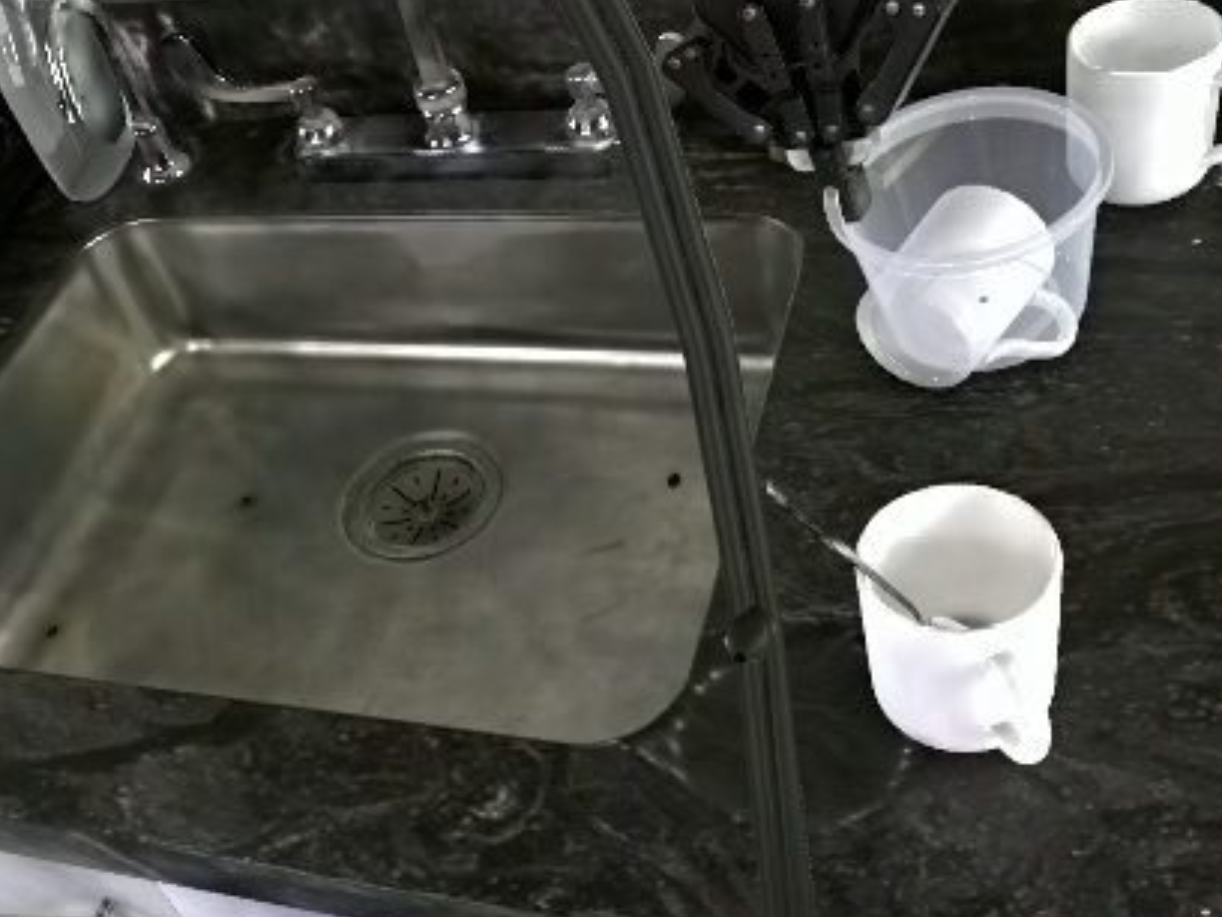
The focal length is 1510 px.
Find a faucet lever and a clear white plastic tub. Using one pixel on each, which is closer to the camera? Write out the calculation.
Faucet lever: pixel (196, 67), depth ≈ 105.7 cm
Clear white plastic tub: pixel (1025, 193), depth ≈ 68.6 cm
Comparison: 68.6 < 105.7
Answer: clear white plastic tub
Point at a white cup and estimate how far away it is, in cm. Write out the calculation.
Position in the image: (968, 558)
Edge pixels: (949, 751), (963, 485)
Size in pixels = √((963 - 949)² + (751 - 485)²) = 266 px
Real size ≈ 11.1 cm
Depth = focal length · real size / size in pixels = 1510 · 11.1 / 266 = 63.0 cm
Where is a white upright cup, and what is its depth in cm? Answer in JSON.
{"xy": [1160, 52], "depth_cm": 84.4}
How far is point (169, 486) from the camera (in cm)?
109.5
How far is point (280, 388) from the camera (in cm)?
114.1
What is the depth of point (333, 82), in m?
1.108
